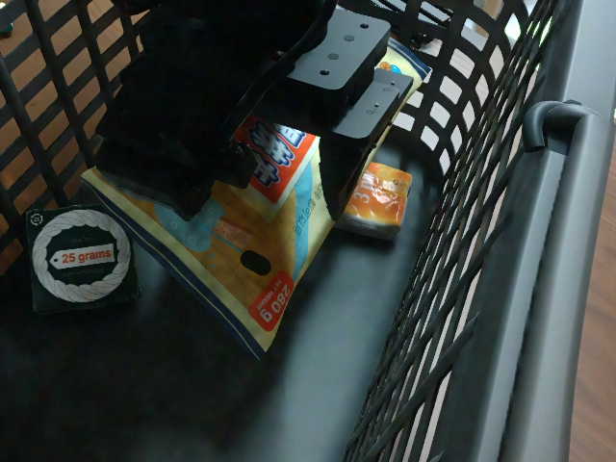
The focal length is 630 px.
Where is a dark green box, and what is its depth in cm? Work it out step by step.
Pixel: (97, 274)
Opposite edges: (29, 263), (134, 251)
Apparent size = √((134 - 29)² + (263 - 251)²) = 106 px
Physical size ≈ 6.1 cm
Distance = focal length · physical size / apparent size = 630 · 6.1 / 106 = 36.3 cm
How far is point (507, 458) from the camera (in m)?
0.111
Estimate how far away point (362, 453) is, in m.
0.273
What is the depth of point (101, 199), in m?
0.327
